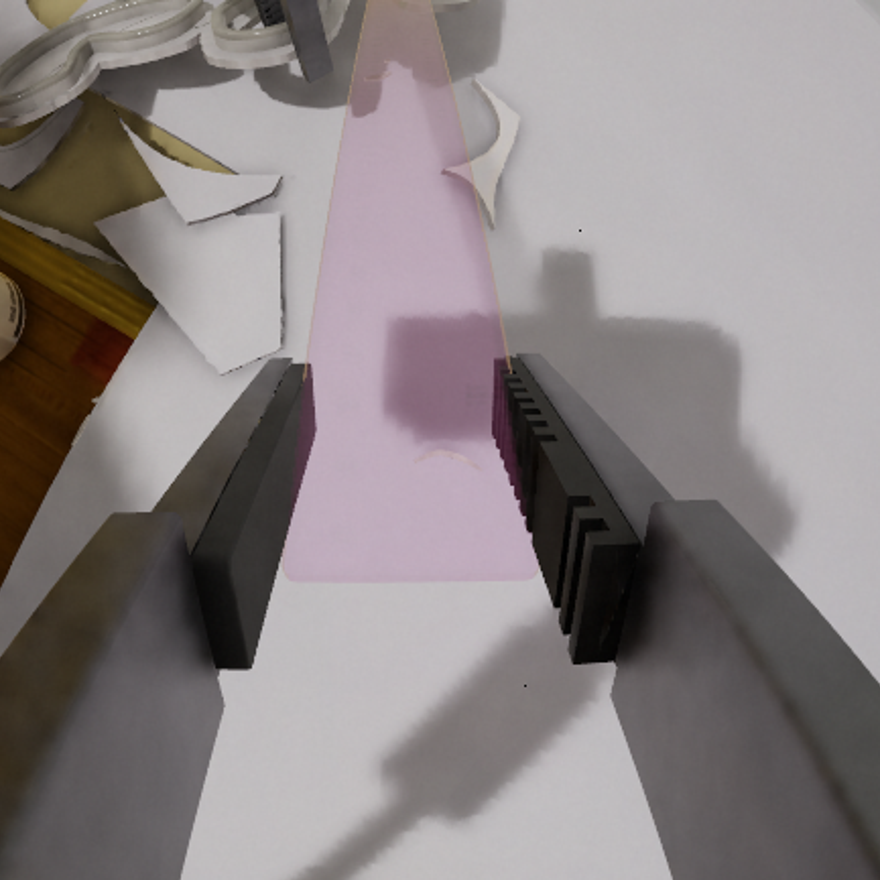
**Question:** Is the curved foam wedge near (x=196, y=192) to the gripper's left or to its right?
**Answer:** Left.

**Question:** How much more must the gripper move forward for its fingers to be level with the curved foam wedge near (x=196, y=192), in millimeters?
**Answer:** ~230 millimeters.

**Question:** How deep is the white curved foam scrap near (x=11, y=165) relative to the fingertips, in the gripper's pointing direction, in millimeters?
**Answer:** ~242 millimeters.

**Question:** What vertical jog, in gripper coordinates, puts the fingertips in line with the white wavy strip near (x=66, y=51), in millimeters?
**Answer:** Up: 120 millimeters.

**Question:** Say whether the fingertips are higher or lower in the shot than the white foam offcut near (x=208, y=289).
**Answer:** Lower.

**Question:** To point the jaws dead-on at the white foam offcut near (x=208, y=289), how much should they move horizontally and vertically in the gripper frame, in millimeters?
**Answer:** Left: 92 millimeters / down: 15 millimeters.

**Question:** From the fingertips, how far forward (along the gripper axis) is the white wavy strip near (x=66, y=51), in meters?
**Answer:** ~0.230 meters.

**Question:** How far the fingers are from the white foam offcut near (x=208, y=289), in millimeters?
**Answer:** ~235 millimeters.

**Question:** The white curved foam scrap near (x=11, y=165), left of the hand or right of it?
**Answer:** Left.

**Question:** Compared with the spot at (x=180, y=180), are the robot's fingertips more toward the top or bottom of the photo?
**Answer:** Bottom.

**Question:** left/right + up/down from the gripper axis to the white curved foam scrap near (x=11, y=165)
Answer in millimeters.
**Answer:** Left: 215 millimeters / up: 64 millimeters.

